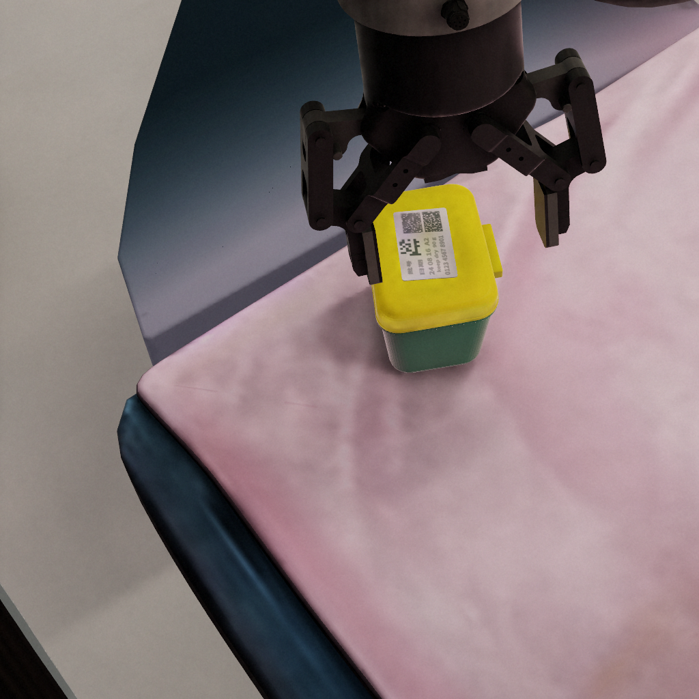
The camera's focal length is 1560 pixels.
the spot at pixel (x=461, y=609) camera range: 32.4 inches
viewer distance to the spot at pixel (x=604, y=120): 39.0 inches
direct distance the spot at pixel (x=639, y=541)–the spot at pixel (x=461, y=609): 4.1 inches
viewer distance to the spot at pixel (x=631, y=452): 34.3 inches
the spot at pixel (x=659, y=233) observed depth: 37.2 inches
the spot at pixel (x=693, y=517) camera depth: 33.4 inches
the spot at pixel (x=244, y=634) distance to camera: 32.9 inches
